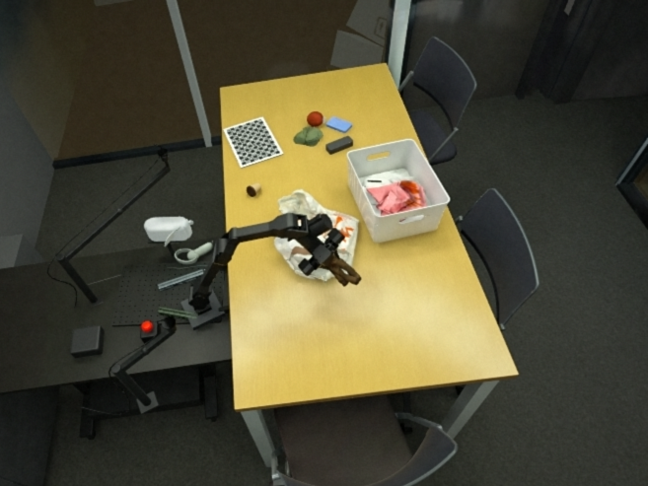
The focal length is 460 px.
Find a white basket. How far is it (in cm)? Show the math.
Position in the image: (414, 165)
Edge pixels: (355, 199), (438, 179)
Apparent span = sqrt((438 - 355)**2 + (199 - 179)**2) = 85 px
Real span ~ 32.9 cm
Depth = focal length * real span / apparent span = 460 * 32.9 / 85 = 178.0 cm
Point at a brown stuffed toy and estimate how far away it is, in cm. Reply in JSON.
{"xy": [334, 268], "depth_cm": 157.1}
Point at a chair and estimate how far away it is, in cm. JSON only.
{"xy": [355, 461], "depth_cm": 158.1}
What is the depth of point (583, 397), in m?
2.377
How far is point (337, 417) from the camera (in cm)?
167.3
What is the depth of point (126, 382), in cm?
149.4
